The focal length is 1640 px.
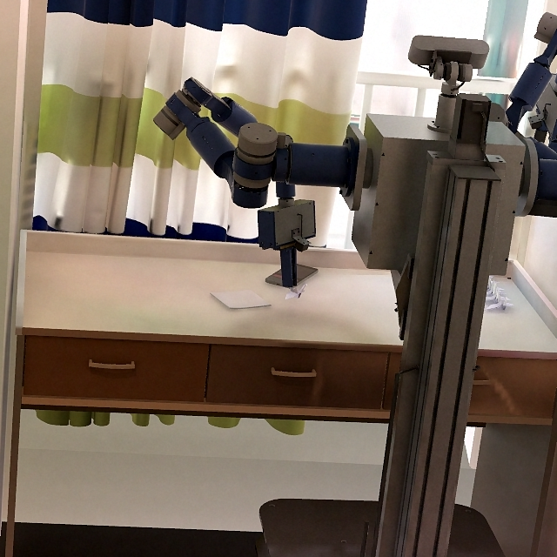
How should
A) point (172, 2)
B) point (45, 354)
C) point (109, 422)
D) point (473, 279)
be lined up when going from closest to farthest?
1. point (473, 279)
2. point (45, 354)
3. point (172, 2)
4. point (109, 422)

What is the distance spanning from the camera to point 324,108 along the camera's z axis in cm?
394.2

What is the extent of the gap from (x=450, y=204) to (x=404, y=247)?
22.7 centimetres

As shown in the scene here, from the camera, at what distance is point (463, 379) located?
120.81 inches

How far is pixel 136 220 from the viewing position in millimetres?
4073

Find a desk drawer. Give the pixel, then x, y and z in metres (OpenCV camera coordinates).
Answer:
(350, 379), at (0.156, 0.220, 3.555)

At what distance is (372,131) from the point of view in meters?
3.194

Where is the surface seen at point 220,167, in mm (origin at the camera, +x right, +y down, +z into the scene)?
(-115, -221, 3263)

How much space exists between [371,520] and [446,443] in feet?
1.859

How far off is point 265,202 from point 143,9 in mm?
806

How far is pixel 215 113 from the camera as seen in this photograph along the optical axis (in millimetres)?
3489

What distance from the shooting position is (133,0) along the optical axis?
380.7 centimetres

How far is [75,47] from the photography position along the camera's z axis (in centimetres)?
386.3

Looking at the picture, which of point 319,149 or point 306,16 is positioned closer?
point 319,149

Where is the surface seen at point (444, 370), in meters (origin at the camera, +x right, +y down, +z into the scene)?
(0.309, 0.171, 3.057)

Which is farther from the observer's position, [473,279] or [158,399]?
[158,399]

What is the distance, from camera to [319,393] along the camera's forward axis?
3.557 meters

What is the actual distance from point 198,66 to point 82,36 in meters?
0.283
